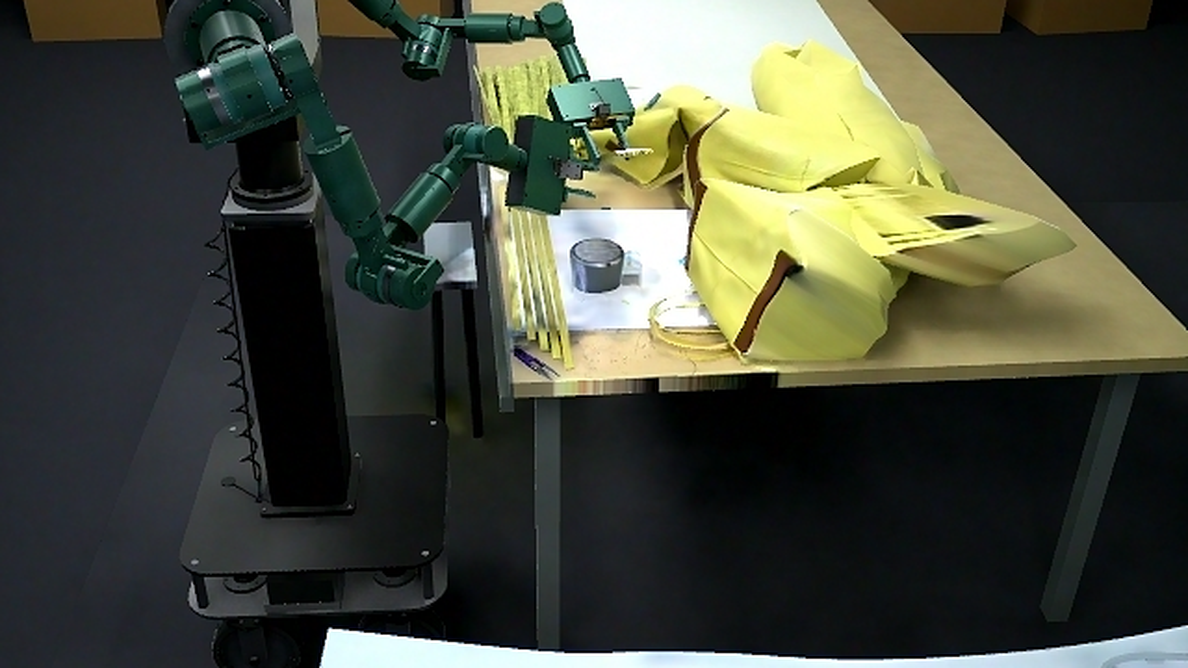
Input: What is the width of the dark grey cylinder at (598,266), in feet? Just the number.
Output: 0.4
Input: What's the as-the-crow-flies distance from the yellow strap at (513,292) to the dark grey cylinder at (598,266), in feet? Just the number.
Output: 0.6
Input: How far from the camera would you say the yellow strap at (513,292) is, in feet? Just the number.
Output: 7.7
